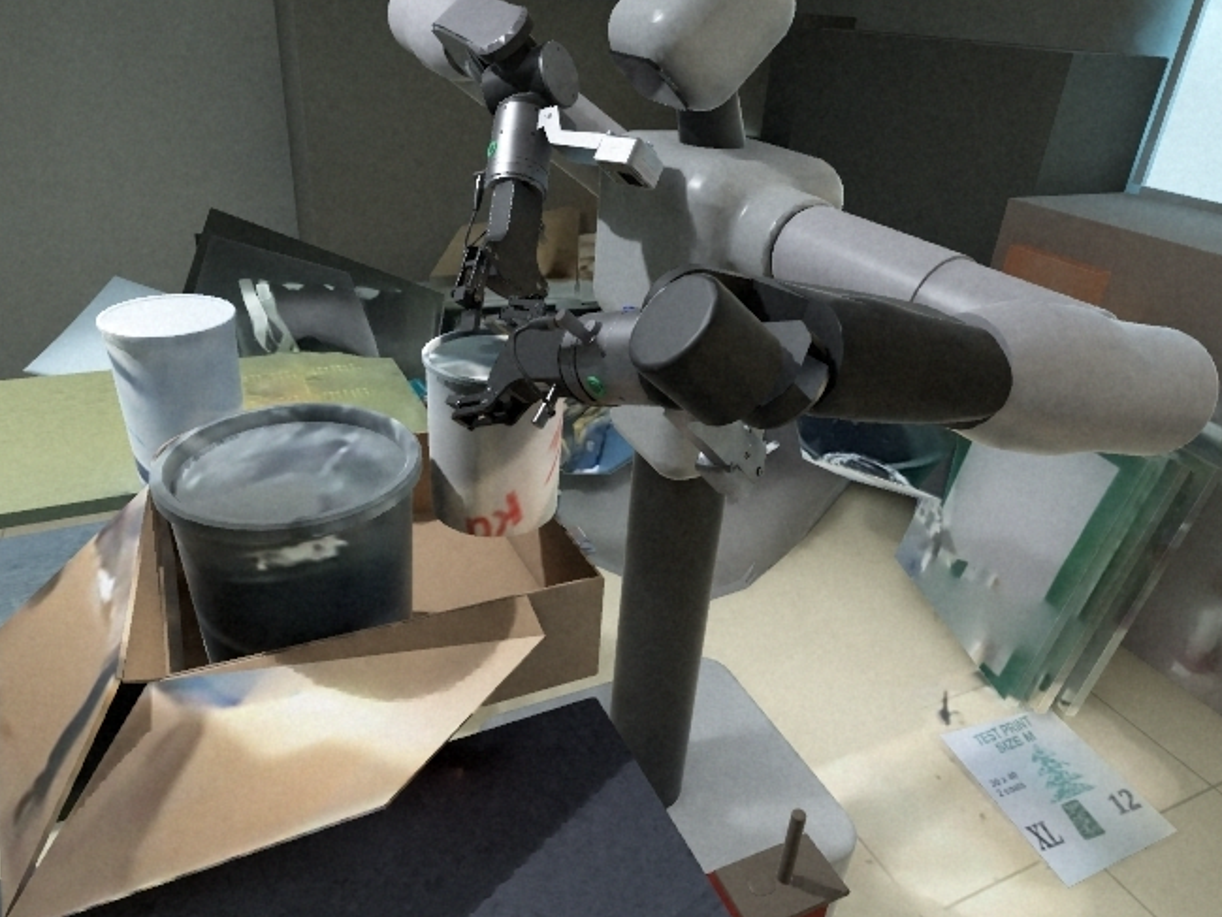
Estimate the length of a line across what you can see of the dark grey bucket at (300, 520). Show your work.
Actual size ≈ 16.7 cm
Endpoints: (179, 548), (412, 495)
Apparent size = √((412 - 179)² + (548 - 495)²) = 239 px
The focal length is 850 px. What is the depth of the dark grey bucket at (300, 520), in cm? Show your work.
Depth = focal length · actual size / apparent size = 850 · 16.7 / 239 = 59.4 cm
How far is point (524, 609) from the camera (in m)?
0.675
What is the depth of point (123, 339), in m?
0.873
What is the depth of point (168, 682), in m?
0.572
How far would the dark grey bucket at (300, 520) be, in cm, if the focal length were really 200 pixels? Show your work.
Depth = focal length · actual size / apparent size = 200 · 16.7 / 239 = 14.0 cm
